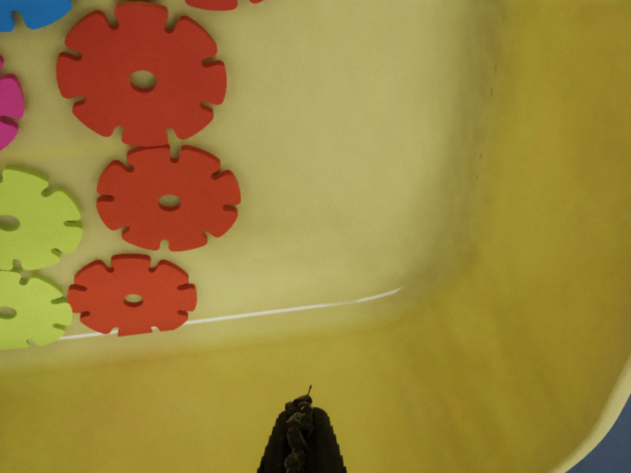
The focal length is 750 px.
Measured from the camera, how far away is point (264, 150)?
170 millimetres

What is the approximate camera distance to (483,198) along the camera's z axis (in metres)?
0.181

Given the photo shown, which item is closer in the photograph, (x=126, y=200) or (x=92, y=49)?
(x=92, y=49)

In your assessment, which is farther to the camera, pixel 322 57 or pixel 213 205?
pixel 213 205

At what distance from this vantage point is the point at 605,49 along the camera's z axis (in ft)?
0.395

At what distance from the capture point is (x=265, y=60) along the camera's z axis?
15.3 cm

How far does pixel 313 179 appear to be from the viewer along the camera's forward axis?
0.178 m

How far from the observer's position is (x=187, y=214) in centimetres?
17.8

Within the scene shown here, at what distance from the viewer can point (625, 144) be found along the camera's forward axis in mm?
121

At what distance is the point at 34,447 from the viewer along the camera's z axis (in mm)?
194

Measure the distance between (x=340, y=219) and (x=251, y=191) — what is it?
0.081ft

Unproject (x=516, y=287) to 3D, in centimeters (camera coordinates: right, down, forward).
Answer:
(4.7, 1.2, 17.5)

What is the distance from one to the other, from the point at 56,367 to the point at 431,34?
13.4cm

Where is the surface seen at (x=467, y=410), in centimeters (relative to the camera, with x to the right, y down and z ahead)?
(3.8, 4.3, 18.7)

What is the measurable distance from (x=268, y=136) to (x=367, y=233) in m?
0.042

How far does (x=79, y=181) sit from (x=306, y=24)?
2.49 inches

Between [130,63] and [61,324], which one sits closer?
[130,63]
